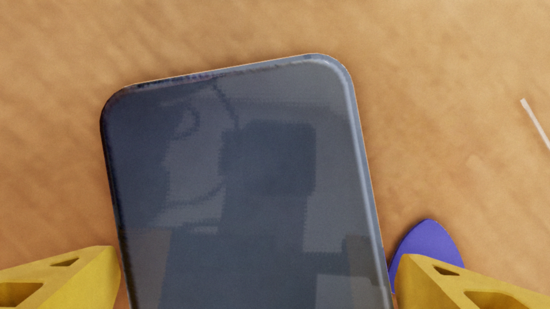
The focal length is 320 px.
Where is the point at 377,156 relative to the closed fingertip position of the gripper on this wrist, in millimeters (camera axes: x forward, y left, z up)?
(25, -42, 30)

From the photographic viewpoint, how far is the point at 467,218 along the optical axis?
0.124 m

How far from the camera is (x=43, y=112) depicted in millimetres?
111

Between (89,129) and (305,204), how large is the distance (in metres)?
0.079

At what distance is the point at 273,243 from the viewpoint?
89 mm

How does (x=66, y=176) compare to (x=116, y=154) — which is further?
(x=66, y=176)

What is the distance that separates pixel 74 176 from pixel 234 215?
2.51 inches

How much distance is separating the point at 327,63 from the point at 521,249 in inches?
4.26

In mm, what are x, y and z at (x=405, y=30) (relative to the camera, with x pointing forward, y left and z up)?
(119, -48, 46)

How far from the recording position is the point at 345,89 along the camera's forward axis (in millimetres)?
91

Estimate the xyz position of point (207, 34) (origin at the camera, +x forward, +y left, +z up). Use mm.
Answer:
(114, 24, 42)

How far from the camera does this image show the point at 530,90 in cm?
12.3

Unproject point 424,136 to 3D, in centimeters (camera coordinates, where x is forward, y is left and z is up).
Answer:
(12.1, -5.6, 0.7)

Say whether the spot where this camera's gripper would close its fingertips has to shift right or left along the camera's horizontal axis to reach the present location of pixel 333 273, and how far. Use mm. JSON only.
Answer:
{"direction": "right", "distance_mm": 20}

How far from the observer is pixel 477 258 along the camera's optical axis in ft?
0.409

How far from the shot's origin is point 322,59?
0.091 metres

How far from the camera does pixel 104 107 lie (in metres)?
0.088

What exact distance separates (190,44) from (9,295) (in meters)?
0.086

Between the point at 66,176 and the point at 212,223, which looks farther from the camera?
the point at 66,176

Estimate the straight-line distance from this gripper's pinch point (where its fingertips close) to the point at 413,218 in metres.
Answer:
0.063

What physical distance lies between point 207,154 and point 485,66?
10.8cm

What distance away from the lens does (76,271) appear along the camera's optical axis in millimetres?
73

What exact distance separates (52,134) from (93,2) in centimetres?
4.7

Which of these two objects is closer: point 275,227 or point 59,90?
point 275,227
